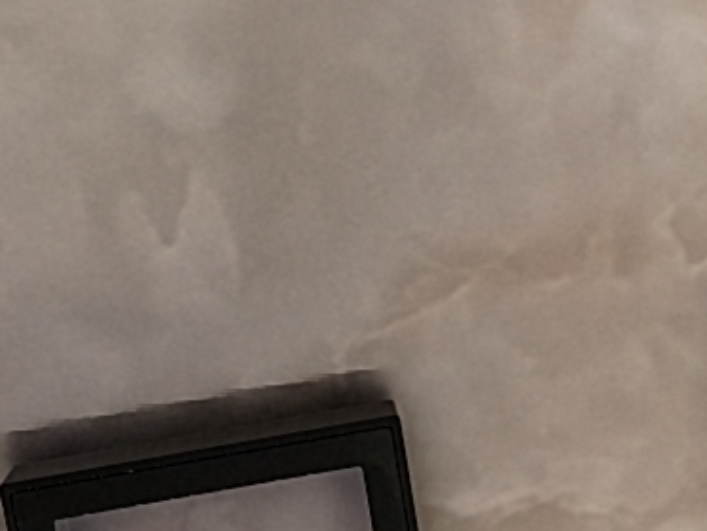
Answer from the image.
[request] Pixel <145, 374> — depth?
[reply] Roughly 8.5 in.
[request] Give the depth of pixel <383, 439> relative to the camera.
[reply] Roughly 8.2 in.
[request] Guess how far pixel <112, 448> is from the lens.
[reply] Roughly 8.5 in.
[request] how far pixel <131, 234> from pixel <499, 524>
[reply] Roughly 3.4 in.
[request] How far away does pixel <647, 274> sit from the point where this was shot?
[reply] Roughly 8.6 in.
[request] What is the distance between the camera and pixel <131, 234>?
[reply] Roughly 8.4 in.
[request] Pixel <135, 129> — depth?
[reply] Roughly 8.2 in.
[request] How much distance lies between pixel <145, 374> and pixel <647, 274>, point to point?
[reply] Roughly 3.7 in.
